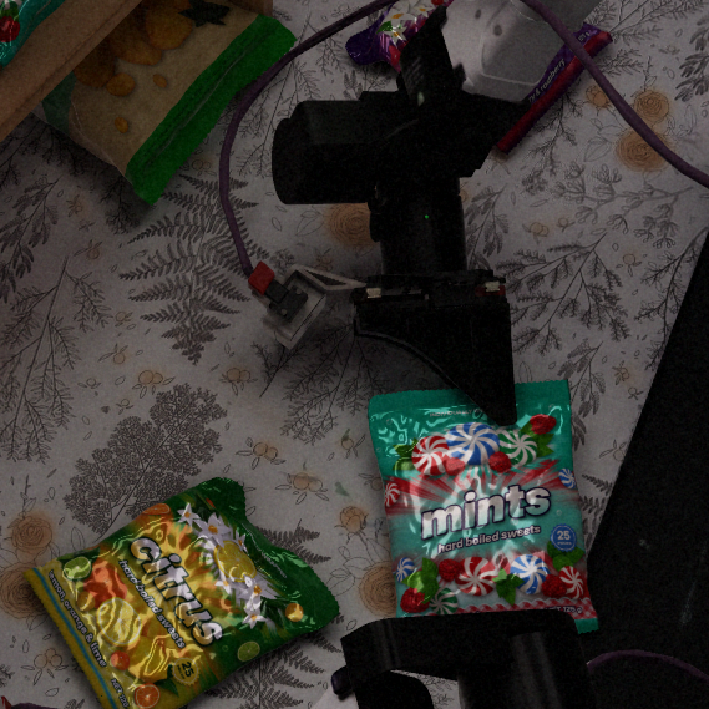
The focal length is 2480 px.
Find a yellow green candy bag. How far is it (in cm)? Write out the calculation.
Location: (190, 604)
Edges: (73, 655), (272, 544)
Apparent size = sqrt((272 - 73)^2 + (655 - 544)^2) = 228 px
Real size ≈ 15.0 cm
Distance = focal length * real size / apparent size = 2480 * 15.0 / 228 = 163.2 cm
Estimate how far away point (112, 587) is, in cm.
159.6
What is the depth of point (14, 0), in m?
1.561
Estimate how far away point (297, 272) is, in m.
1.650
